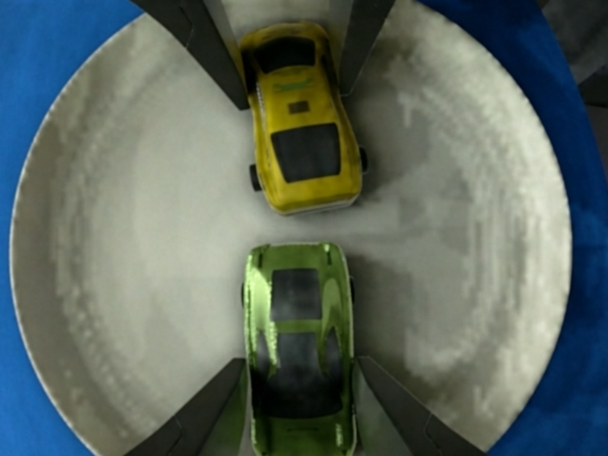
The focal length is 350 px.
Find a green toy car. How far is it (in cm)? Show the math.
Location: (302, 400)
Edges: (247, 361), (352, 355)
Size in the image = √((352 − 247)² + (361 − 355)²) = 105 px
Actual size ≈ 3.1 cm
Depth = focal length × actual size ÷ size in the image = 350 × 3.1 ÷ 105 = 10.3 cm
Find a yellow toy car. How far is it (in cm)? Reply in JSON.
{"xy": [291, 131], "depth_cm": 9.8}
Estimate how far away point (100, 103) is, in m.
0.116
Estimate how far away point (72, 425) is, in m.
0.099
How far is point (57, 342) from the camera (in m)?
0.112
